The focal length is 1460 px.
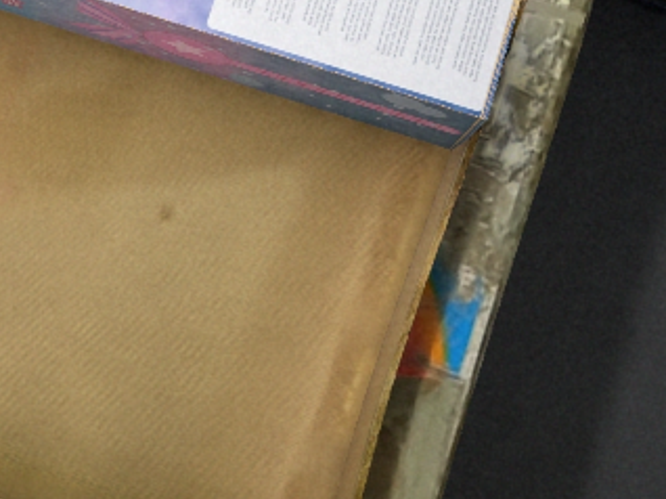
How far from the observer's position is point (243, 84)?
88.3 centimetres

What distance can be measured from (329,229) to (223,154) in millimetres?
79

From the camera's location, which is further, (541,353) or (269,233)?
(541,353)

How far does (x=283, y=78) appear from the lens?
83.7cm

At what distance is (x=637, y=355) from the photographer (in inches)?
52.15

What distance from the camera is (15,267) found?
0.861m

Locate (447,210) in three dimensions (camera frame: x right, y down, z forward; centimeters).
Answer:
(6.5, -2.2, 83.9)

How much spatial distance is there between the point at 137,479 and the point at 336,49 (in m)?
0.273

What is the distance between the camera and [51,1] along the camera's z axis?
0.817 meters

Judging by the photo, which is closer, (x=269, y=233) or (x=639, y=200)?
(x=269, y=233)

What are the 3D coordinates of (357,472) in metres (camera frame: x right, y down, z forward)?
(0.013, 0.123, 0.828)

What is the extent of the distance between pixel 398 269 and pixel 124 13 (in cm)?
22.5

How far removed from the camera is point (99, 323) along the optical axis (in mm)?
862

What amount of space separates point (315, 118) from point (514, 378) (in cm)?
49.8

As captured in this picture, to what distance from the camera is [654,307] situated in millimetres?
1331

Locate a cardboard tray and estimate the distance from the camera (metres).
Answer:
(246, 300), 0.871 metres

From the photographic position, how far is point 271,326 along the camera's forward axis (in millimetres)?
870
